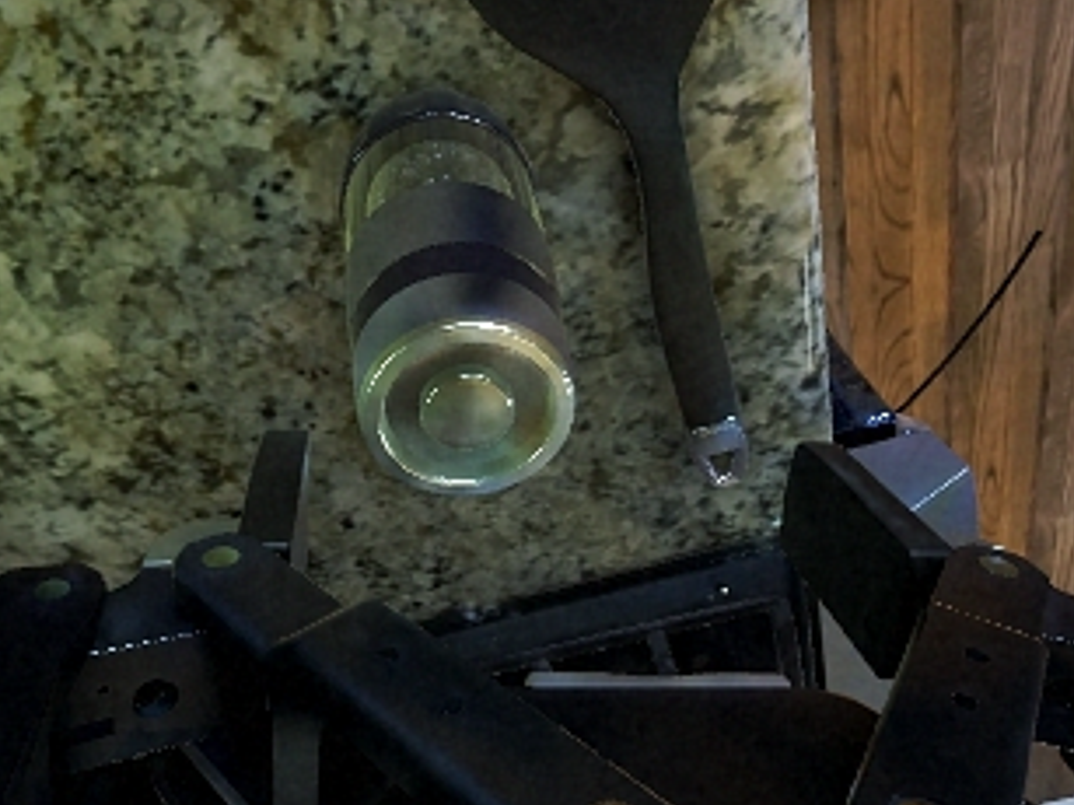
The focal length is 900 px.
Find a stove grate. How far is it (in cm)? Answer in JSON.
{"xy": [537, 659], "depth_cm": 44.4}
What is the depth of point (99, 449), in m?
0.36
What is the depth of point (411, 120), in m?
0.26
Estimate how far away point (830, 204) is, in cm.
136.5
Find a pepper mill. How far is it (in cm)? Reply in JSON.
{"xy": [411, 180], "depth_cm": 23.1}
